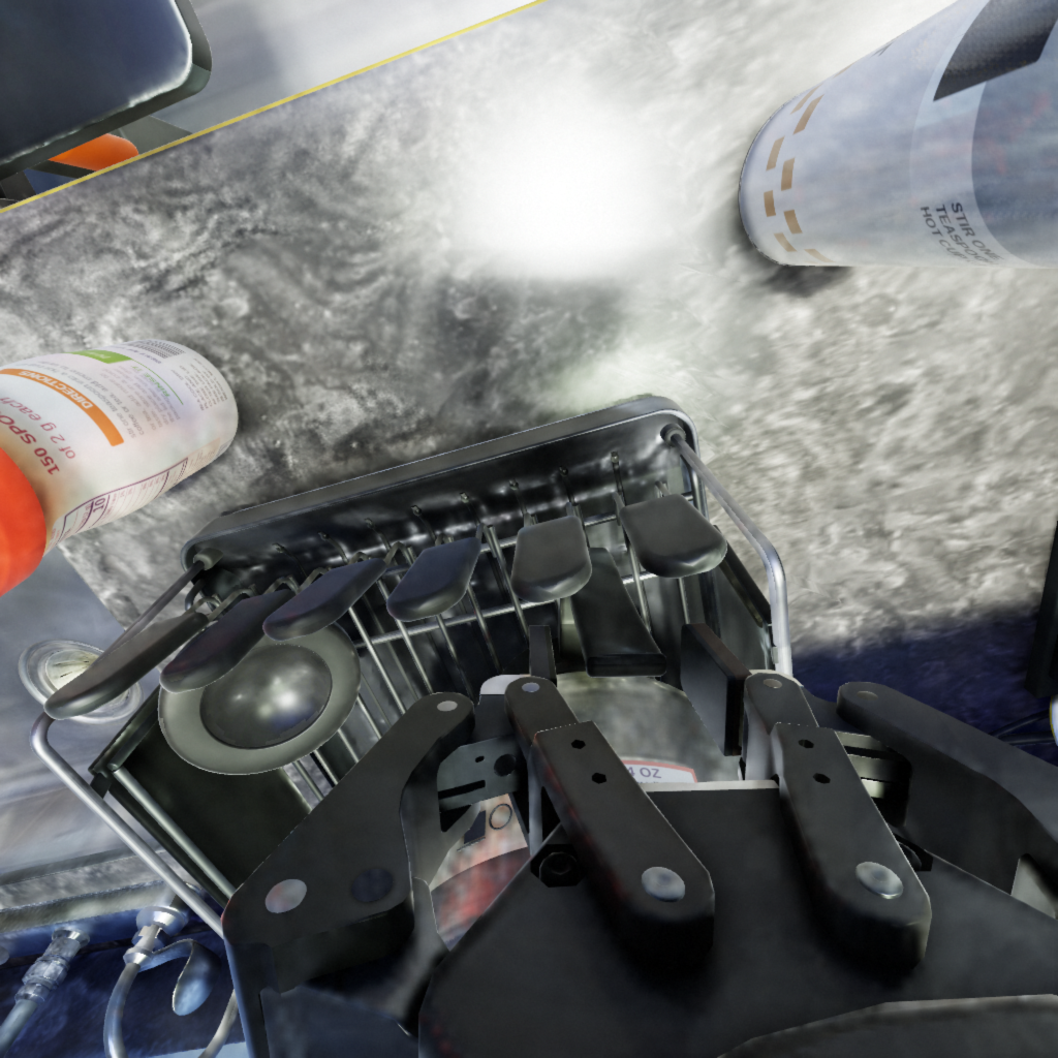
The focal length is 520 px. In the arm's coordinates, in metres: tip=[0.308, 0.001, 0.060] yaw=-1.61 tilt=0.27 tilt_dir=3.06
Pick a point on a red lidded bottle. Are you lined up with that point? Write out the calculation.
Red lidded bottle: at (113, 401)
Spot straight below the gripper: (611, 638)
Offset right in the picture ≈ -0.198 m
Offset up in the picture ≈ 0.062 m
Picture right, in the arm's axes = (cos(yaw), sin(yaw)) = (cos(-1.61), sin(-1.61)) = (-0.039, -0.999)
Picture up, in the arm's axes = (-sin(yaw), cos(yaw)) = (0.999, -0.039)
Move = offset right · picture right + offset up · picture up = -0.198 · (-0.039, -0.999) + 0.062 · (0.999, -0.039) = (0.070, 0.195) m
Goal = tip + move = (0.308, 0.001) + (0.070, 0.195) = (0.378, 0.196) m
Distance to move = √(0.070² + 0.195²) = 0.207 m
Lined up (within 0.02 m)? 0.207 ≥ 0.02, so no
